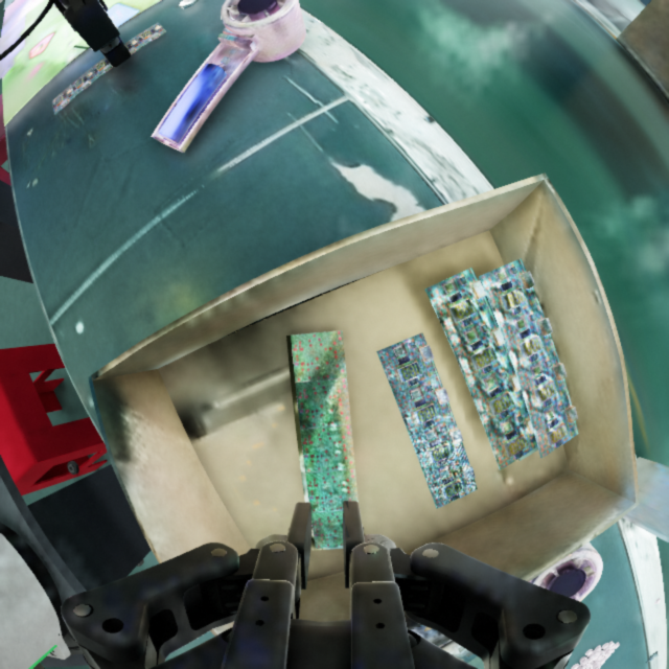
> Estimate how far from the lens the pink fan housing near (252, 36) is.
178 mm.
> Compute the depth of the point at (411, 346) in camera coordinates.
203 mm.
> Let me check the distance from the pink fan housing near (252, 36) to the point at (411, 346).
249 mm.
